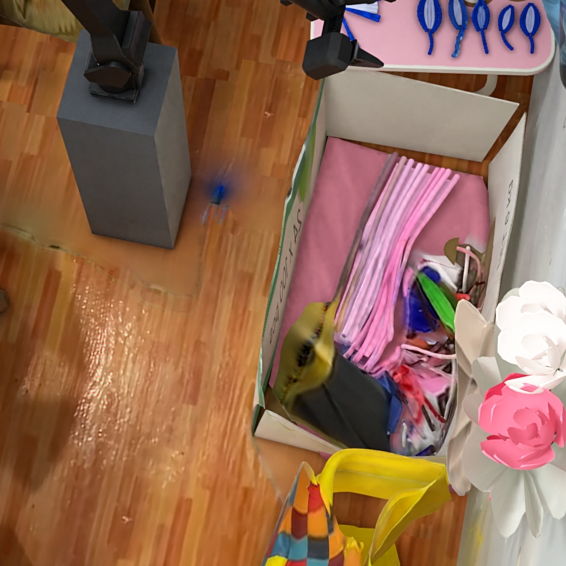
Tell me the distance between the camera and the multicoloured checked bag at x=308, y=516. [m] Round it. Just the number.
2.2
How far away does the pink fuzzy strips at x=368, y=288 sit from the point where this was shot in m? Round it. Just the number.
2.5
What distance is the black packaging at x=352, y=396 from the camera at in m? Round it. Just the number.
2.4
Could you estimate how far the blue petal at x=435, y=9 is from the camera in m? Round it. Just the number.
2.4
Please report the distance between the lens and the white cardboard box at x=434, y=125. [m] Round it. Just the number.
2.5
